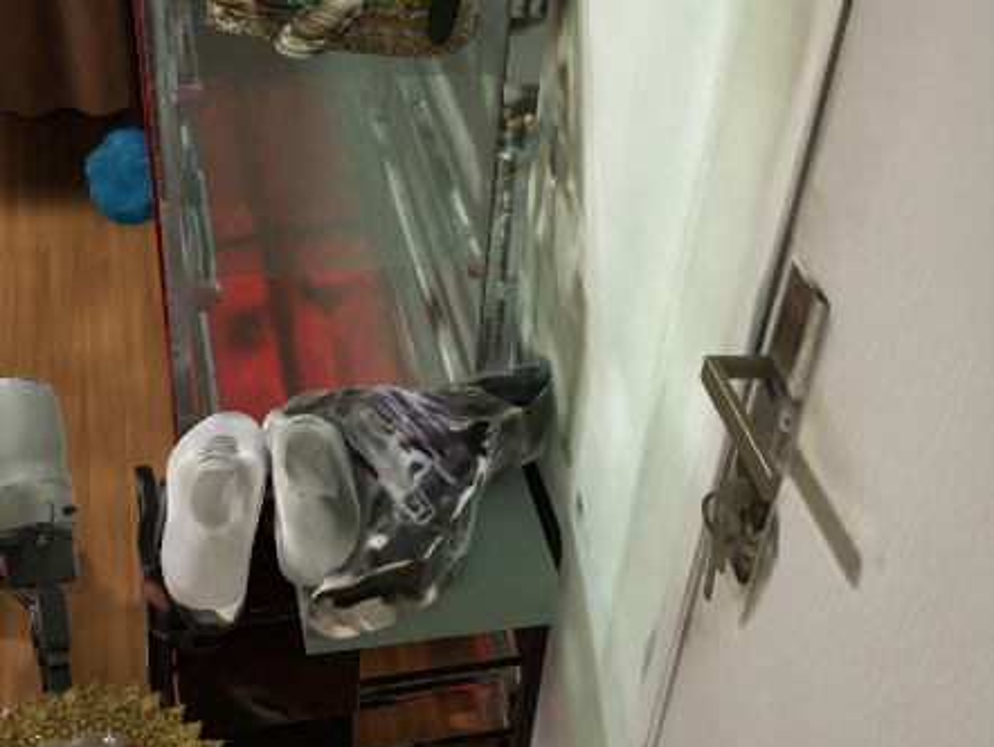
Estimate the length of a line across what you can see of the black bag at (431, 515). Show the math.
Real span ≈ 24.5 cm
Endpoints: (401, 385), (449, 587)
Apparent span = √((449 − 401)² + (587 − 385)²) = 208 px
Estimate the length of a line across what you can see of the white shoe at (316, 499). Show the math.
Real span ≈ 9.3 cm
Endpoints: (274, 502), (357, 498)
Apparent span = √((357 − 274)² + (502 − 498)²) = 83 px
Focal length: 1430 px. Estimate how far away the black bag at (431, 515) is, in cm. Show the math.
Depth = focal length × real span / apparent span = 1430 × 24.5 / 208 = 168.4 cm
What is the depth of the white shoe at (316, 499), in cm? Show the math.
Depth = focal length × real span / apparent span = 1430 × 9.3 / 83 = 160.2 cm
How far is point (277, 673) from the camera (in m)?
1.68
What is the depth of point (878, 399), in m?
0.94
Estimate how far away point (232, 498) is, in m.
1.59
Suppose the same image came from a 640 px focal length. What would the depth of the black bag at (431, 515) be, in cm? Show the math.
Depth = focal length × real span / apparent span = 640 × 24.5 / 208 = 75.4 cm
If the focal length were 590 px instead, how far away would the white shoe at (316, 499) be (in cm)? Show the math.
Depth = focal length × real span / apparent span = 590 × 9.3 / 83 = 66.1 cm
